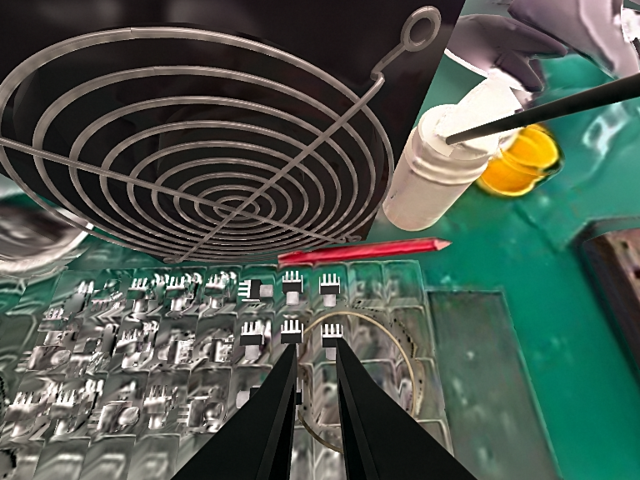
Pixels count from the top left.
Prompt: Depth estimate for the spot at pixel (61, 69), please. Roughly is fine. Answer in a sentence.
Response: The distance from the camera to the spot at pixel (61, 69) comes out to 7 centimeters.

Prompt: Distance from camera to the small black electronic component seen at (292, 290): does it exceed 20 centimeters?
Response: no

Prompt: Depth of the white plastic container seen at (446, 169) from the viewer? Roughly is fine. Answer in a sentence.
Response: From where the picture was taken, the white plastic container seen at (446, 169) is about 10 centimeters away.

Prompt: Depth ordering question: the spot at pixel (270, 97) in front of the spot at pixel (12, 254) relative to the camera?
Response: yes

